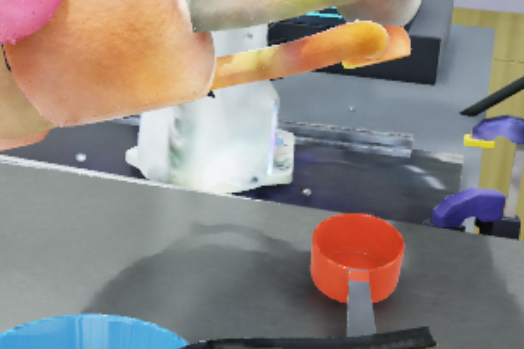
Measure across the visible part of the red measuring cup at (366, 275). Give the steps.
Real span ≈ 5.8 cm
Edge pixels: (311, 275), (398, 275)
Span in pixels = 398 - 311 = 87 px
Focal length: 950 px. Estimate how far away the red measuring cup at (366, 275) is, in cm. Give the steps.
Depth = focal length × real span / span in pixels = 950 × 5.8 / 87 = 63.3 cm
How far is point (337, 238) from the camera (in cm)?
66.8
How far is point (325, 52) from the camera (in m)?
0.306
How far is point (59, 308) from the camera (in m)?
0.613
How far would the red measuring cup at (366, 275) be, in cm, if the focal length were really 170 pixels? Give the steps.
Depth = focal length × real span / span in pixels = 170 × 5.8 / 87 = 11.3 cm
